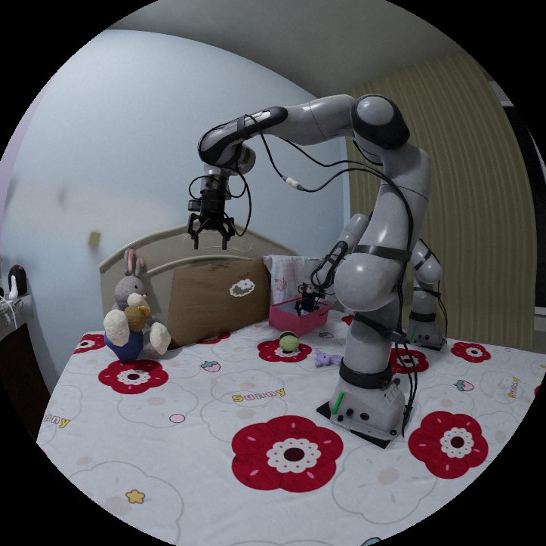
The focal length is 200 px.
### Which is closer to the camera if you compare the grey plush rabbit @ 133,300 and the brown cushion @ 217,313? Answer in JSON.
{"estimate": "grey plush rabbit"}

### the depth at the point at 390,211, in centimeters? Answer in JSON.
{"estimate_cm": 31.1}

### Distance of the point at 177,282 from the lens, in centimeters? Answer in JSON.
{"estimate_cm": 82.4}

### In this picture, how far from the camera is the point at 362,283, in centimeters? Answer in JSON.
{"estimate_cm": 29.7}

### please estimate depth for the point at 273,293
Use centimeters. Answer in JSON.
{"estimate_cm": 117.0}

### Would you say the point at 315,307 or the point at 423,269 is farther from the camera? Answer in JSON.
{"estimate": "point at 315,307"}

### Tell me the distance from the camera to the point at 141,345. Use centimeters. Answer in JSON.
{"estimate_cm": 59.0}

